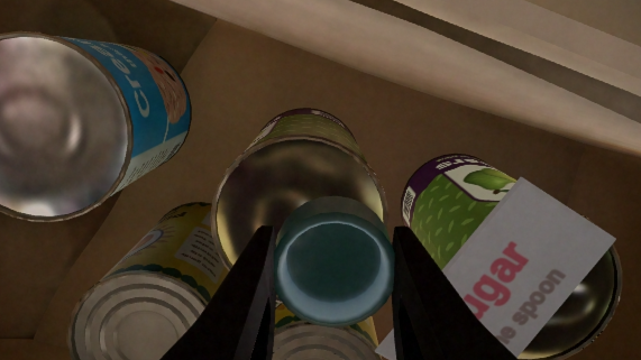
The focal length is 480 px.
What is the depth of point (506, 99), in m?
0.10
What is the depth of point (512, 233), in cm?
15.0
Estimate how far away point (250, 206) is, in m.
0.15
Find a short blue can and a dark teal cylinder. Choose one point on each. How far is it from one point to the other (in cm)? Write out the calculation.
Short blue can: pixel (85, 110), depth ≈ 16.1 cm
Dark teal cylinder: pixel (349, 275), depth ≈ 11.2 cm
Difference across the image ≈ 9.8 cm
Depth difference = 16.1 - 11.2 = 4.9 cm
Distance = sqrt(difference across the image^2 + depth difference^2) = sqrt(9.8^2 + 4.9^2) = 11.0 cm
